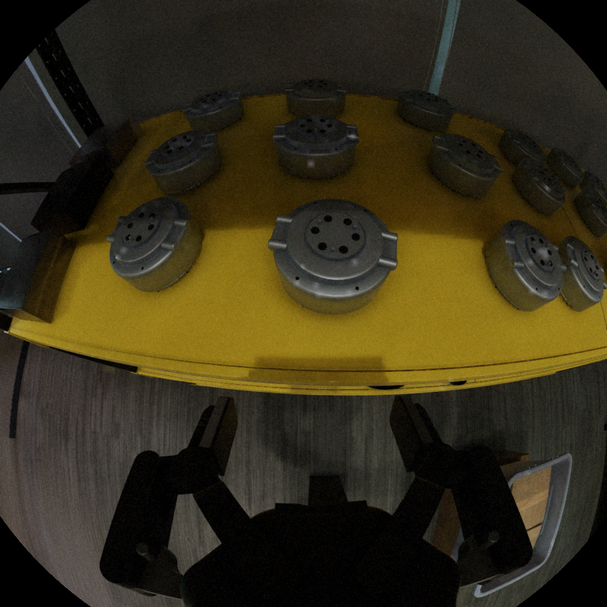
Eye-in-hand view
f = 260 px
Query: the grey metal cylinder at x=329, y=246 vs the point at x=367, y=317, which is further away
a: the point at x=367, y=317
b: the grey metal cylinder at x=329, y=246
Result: a
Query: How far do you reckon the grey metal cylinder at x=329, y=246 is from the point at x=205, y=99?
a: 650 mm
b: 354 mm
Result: b
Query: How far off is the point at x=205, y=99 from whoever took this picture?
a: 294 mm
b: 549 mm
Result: a
